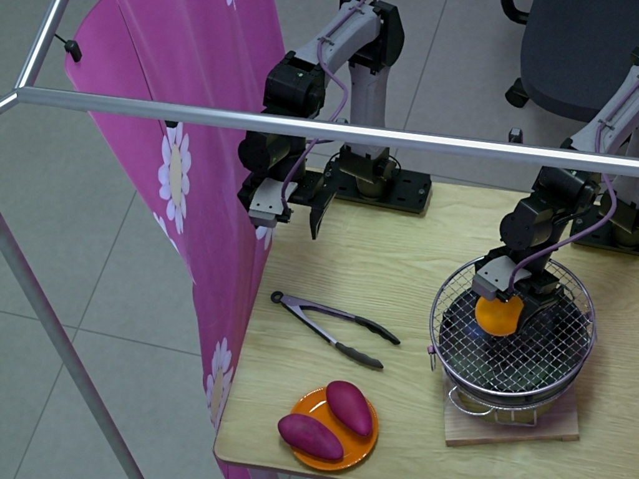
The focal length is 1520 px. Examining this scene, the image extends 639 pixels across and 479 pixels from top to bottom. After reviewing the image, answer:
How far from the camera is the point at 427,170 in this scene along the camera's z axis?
3.696m

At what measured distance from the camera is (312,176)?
7.753 ft

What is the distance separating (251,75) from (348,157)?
249 millimetres

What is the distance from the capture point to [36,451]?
3418 mm

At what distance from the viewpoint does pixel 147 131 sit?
1.976 m

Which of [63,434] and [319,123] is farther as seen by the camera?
[63,434]

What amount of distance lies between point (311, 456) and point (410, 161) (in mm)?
1340

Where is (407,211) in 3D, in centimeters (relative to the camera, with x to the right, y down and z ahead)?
(15.8, -5.0, 273.9)

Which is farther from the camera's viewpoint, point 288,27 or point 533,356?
point 288,27

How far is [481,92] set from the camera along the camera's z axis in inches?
149.66

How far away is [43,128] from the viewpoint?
3902mm

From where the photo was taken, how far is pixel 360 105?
8.332 ft

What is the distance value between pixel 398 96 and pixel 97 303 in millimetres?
912

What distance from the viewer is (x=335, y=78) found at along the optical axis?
2.224 metres

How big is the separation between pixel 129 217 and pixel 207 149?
147.9 centimetres

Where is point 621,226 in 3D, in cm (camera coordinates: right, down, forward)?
(50.3, -2.2, 253.4)

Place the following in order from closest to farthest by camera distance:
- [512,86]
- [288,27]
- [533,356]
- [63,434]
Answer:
1. [533,356]
2. [63,434]
3. [512,86]
4. [288,27]
